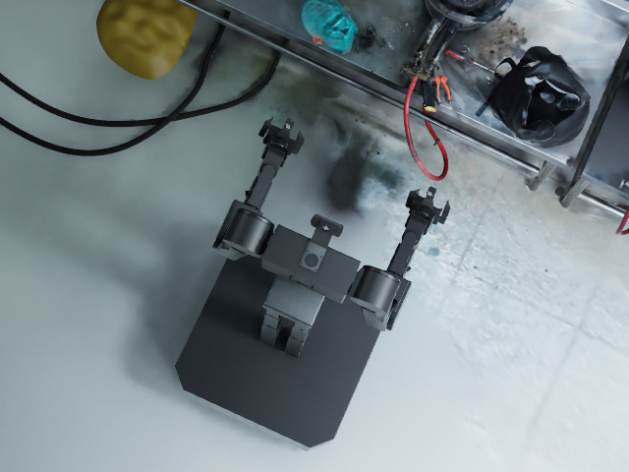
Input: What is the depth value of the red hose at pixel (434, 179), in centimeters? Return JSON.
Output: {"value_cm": 399}
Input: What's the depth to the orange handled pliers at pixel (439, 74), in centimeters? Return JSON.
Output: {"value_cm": 389}
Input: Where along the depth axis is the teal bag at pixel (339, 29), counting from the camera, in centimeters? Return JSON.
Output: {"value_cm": 388}
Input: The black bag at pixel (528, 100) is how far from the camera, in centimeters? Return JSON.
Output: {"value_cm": 369}
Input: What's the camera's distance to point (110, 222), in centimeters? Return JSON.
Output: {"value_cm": 414}
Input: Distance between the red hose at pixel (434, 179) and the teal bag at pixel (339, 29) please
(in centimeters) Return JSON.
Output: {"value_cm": 64}
